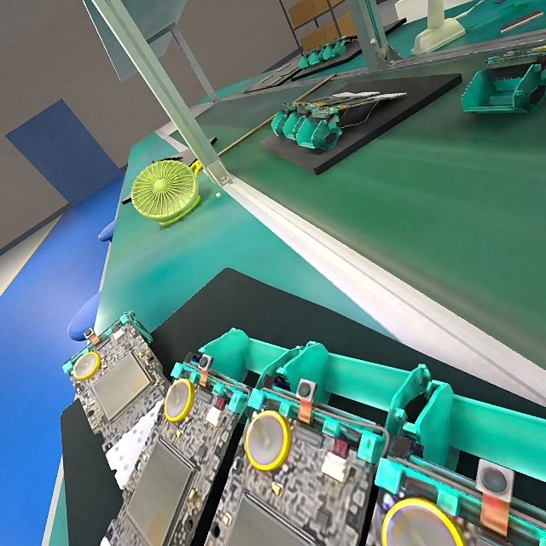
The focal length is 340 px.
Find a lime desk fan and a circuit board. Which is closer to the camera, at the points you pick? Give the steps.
Lime desk fan: at (166, 196), depth ≈ 68.8 cm
Circuit board: at (326, 123), depth ≈ 50.5 cm
Compare the depths: 50.5 < 68.8
Closer: circuit board
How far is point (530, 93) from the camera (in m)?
0.338
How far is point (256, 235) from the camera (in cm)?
45.4
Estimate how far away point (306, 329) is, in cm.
25.6
